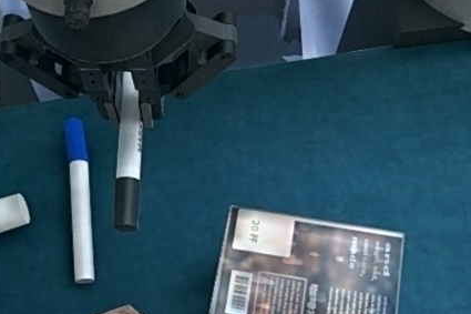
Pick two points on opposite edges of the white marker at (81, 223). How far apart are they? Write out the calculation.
Actual size ≈ 9.9 cm
Endpoints: (78, 160), (84, 282)
Apparent size = √((84 − 78)² + (282 − 160)²) = 122 px
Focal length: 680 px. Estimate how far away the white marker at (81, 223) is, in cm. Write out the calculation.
Distance from the camera = focal length × actual size ÷ apparent size = 680 × 9.9 ÷ 122 = 55.2 cm
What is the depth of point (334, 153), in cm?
53.9
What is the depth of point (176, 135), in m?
0.556
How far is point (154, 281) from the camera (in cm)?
52.1
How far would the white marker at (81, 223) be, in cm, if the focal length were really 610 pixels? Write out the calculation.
Distance from the camera = focal length × actual size ÷ apparent size = 610 × 9.9 ÷ 122 = 49.5 cm
